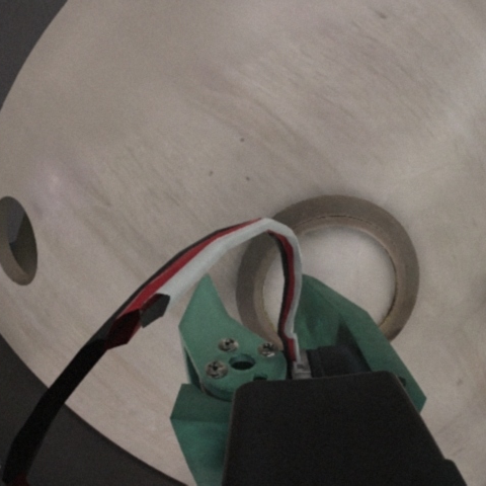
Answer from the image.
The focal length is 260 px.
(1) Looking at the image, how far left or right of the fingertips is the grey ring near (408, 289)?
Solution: 8.3 cm to the right
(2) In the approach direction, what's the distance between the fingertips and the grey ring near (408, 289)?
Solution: 0.9 cm
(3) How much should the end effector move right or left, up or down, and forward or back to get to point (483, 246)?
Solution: 14.0 cm to the right / 3.1 cm up / 0.8 cm forward
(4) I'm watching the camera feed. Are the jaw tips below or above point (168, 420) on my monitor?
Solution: above
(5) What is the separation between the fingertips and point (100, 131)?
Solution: 13.4 cm
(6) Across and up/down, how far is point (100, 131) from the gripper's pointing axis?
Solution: 9.2 cm to the left / 9.5 cm up
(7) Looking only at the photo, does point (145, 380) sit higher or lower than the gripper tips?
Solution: lower
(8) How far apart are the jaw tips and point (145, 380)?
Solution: 11.7 cm
